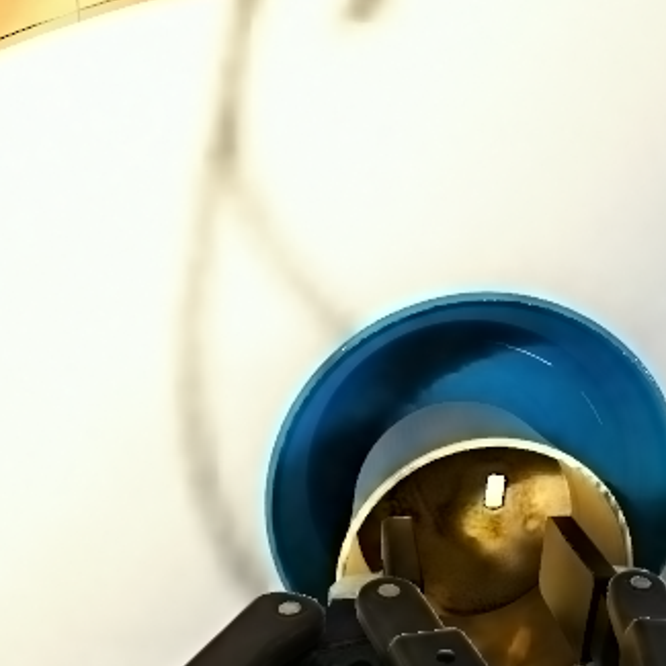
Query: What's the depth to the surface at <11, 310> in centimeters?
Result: 21.1
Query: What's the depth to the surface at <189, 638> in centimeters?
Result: 22.1
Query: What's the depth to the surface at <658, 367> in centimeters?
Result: 20.4
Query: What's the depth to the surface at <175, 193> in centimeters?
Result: 20.5
